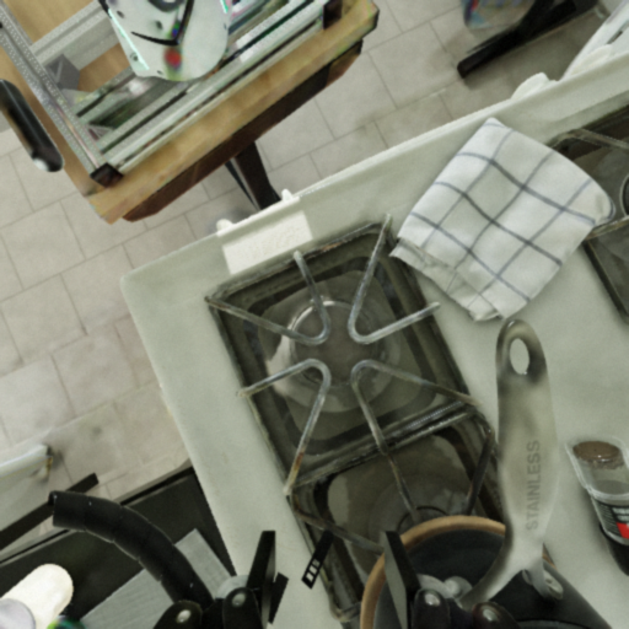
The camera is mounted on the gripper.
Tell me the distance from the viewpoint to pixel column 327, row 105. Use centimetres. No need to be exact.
125 cm.

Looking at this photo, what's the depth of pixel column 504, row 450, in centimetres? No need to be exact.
13 cm.

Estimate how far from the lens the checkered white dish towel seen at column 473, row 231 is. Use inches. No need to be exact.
11 in.

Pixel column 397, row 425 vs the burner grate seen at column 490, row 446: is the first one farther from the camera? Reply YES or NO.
YES.

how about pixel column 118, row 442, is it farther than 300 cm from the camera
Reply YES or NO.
NO.

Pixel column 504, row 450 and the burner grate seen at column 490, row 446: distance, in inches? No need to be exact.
6 in.

